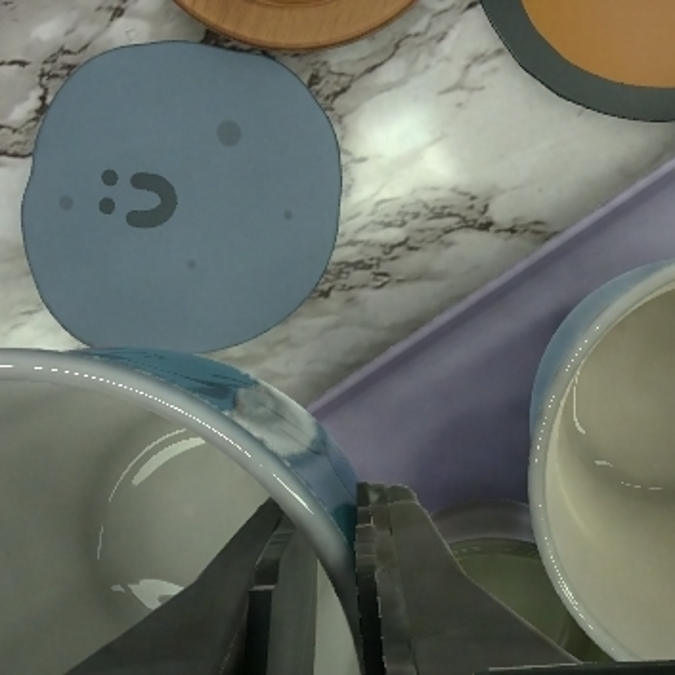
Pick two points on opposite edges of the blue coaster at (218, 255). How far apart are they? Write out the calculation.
Actual size ≈ 8.4 cm
Edges: (27, 187), (340, 206)
Size in pixels = √((340 - 27)² + (206 - 187)²) = 314 px
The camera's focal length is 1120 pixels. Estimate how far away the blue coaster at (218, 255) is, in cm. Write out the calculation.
Distance = focal length · actual size / size in pixels = 1120 · 8.4 / 314 = 30.0 cm
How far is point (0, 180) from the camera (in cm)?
30.5
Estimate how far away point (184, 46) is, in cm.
29.4
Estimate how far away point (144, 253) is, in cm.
30.2
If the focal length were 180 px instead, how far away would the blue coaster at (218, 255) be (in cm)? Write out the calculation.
Distance = focal length · actual size / size in pixels = 180 · 8.4 / 314 = 4.8 cm
